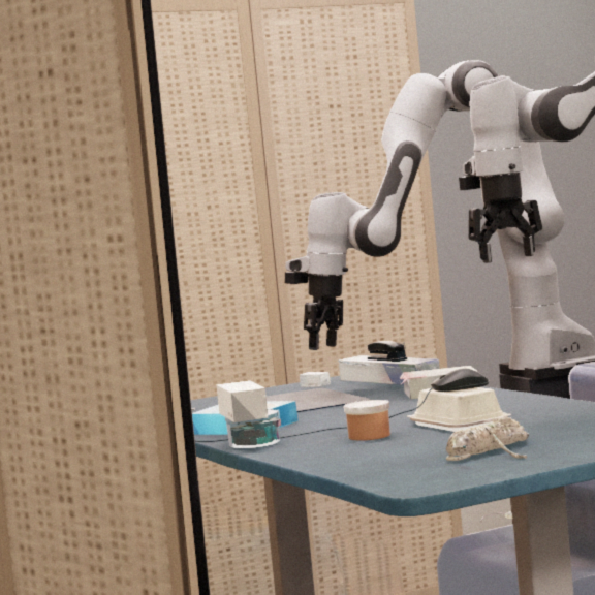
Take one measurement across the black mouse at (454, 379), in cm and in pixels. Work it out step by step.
Physical size ≈ 10.0 cm
Edges: (430, 383), (483, 376)
Apparent size = √((483 - 430)² + (383 - 376)²) = 53 px
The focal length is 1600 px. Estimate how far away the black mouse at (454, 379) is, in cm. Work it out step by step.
Distance from the camera = focal length × physical size / apparent size = 1600 × 10.0 / 53 = 301.9 cm
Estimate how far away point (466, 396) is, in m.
2.948
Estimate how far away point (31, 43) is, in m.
2.162
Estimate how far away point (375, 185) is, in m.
4.314
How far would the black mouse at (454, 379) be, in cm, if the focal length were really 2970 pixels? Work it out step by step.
Distance from the camera = focal length × physical size / apparent size = 2970 × 10.0 / 53 = 560.4 cm
